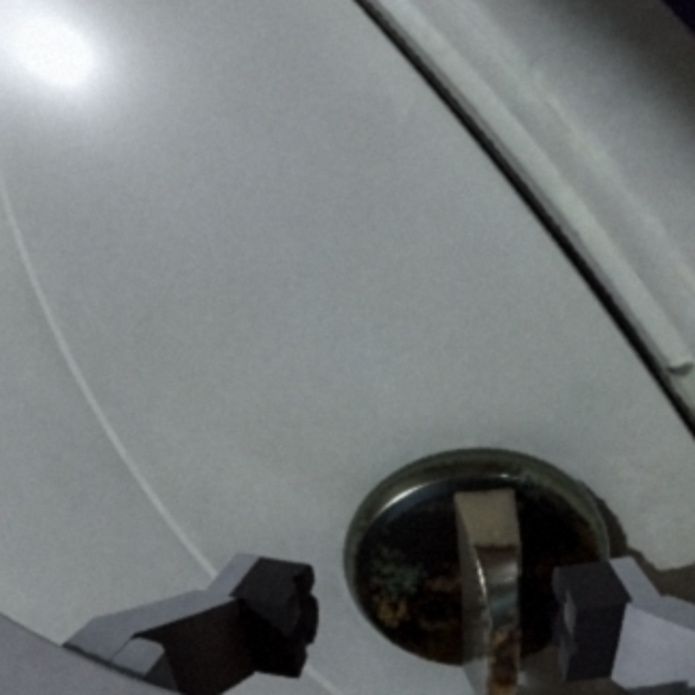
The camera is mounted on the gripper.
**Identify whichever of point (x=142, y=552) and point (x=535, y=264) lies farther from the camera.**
point (x=142, y=552)

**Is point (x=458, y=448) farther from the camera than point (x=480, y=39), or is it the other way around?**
point (x=458, y=448)

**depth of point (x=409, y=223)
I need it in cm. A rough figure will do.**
10

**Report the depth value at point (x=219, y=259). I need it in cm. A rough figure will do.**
11

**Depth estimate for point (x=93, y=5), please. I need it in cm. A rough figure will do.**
11

